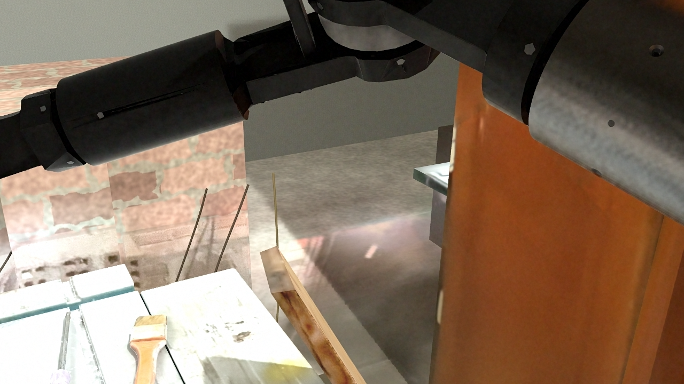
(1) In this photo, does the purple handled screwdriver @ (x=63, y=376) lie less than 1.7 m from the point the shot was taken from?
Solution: Yes
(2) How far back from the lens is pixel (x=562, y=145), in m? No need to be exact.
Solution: 0.30
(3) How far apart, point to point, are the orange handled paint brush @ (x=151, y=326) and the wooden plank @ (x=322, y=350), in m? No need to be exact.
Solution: 0.30
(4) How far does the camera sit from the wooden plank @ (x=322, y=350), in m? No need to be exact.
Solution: 0.68
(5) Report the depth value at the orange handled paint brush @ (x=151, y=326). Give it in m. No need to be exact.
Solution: 0.87
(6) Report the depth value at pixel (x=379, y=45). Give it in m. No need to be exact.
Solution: 0.39
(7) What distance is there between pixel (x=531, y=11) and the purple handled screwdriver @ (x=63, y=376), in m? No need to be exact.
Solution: 0.69
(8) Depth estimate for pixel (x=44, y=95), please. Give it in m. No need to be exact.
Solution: 0.43
